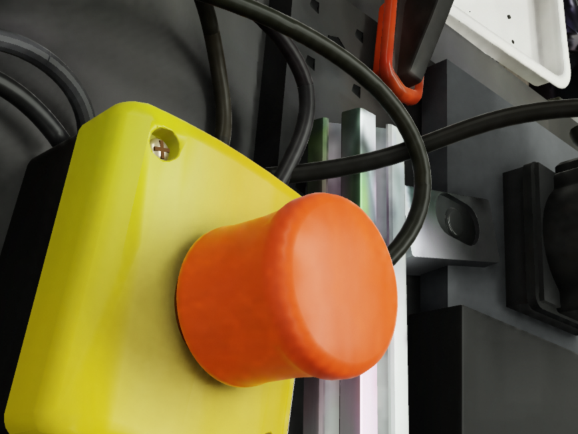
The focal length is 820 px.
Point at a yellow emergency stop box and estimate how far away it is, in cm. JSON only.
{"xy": [283, 293], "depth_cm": 15.7}
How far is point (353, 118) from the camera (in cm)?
28.5
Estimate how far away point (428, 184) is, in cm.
27.3
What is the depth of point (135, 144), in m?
0.193
